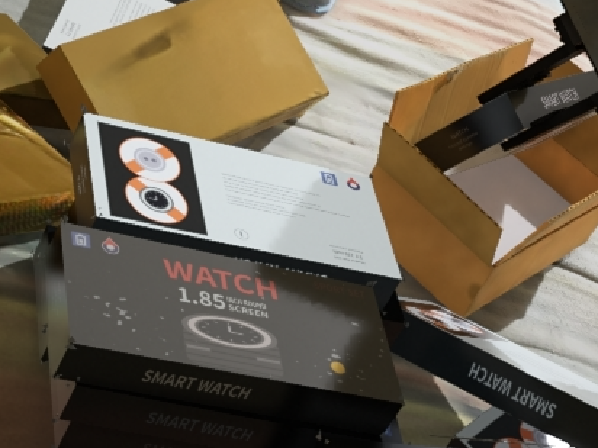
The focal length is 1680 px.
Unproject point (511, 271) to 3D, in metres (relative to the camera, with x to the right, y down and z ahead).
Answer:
(0.157, 0.035, 1.249)

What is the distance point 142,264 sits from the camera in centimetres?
94.5

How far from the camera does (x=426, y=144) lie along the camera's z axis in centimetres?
121.3

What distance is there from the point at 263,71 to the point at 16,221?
0.256 m

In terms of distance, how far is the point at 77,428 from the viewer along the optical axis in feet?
3.026

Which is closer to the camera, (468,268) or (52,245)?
(52,245)

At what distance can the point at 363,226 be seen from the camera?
3.485 feet

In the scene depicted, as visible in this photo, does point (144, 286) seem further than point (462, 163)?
No

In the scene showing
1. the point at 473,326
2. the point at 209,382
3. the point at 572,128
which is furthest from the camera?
the point at 572,128

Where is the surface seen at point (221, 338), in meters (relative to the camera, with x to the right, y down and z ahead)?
(-0.043, 0.063, 0.927)

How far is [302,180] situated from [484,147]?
17.6cm

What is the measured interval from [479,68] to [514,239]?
13.5cm

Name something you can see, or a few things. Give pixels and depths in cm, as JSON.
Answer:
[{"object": "watch box", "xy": [581, 405], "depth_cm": 102.6}]

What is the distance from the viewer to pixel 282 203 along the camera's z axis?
1044 mm

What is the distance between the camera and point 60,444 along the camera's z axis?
0.929 m

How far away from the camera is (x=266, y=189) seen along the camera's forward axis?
41.27 inches

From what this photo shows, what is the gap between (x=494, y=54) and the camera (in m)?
1.313

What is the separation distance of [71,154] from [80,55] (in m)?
0.139
